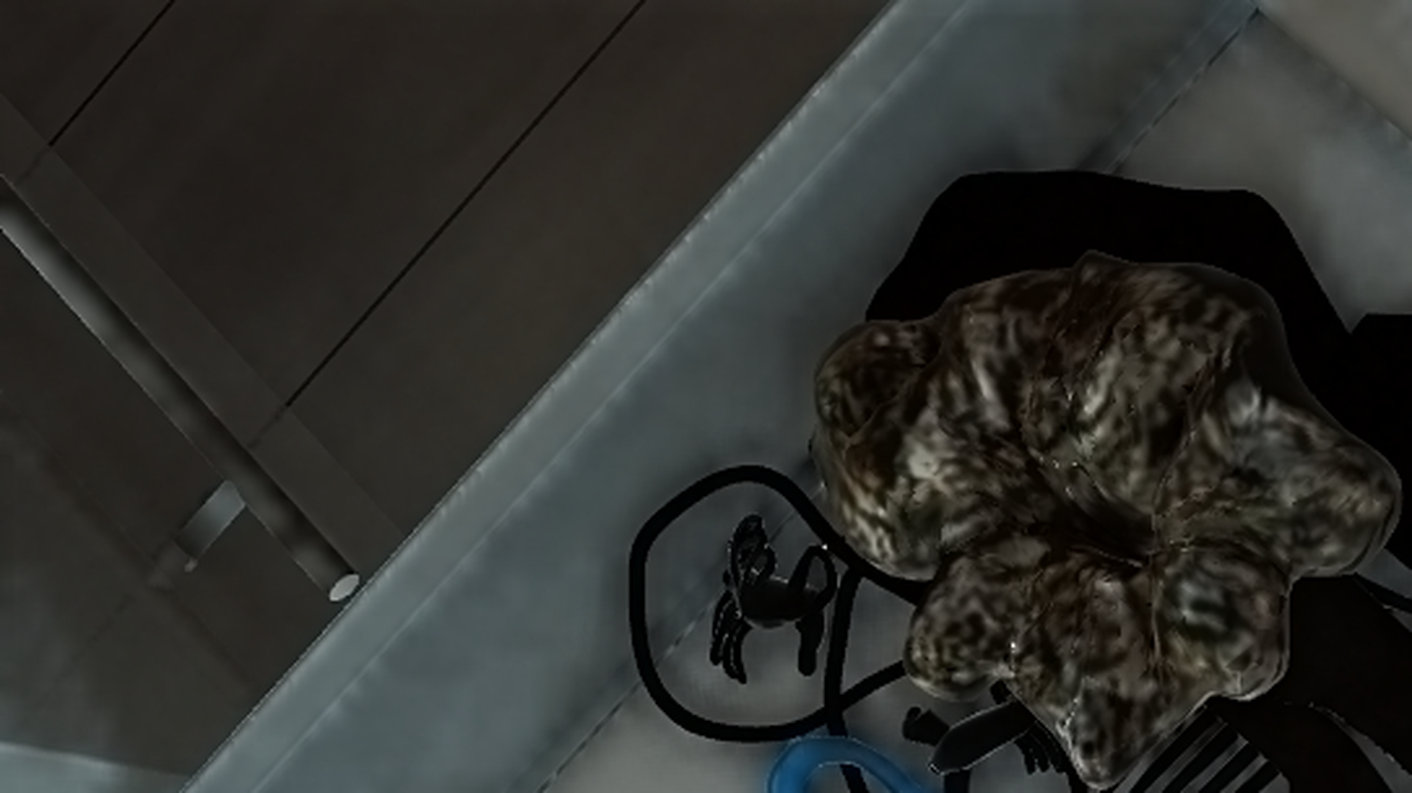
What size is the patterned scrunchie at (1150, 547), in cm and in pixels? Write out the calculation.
Physical span ~ 9.6 cm
Edge pixels: (975, 283), (1227, 696)
Span in the image = sqrt((1227 - 975)**2 + (696 - 283)**2) = 484 px
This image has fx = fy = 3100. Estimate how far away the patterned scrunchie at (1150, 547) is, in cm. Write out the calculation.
Depth = focal length * physical span / span in the image = 3100 * 9.6 / 484 = 61.5 cm
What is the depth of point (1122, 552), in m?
0.632
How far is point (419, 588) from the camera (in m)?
0.634
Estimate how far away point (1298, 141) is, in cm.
65.5
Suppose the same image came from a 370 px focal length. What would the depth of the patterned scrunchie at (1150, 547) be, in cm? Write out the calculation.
Depth = focal length * physical span / span in the image = 370 * 9.6 / 484 = 7.3 cm
